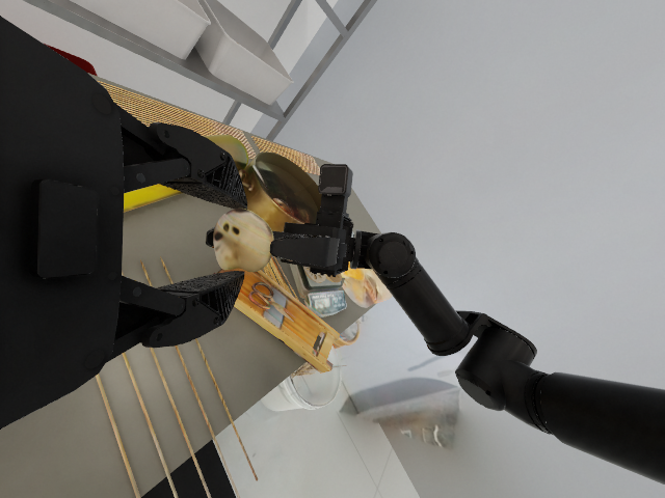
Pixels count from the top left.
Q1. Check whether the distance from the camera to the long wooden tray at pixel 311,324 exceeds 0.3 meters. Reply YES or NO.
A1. YES

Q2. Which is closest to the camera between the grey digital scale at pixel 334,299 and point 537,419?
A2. point 537,419

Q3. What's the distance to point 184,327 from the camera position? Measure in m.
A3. approximately 0.114 meters

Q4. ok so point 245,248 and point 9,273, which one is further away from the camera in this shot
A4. point 245,248

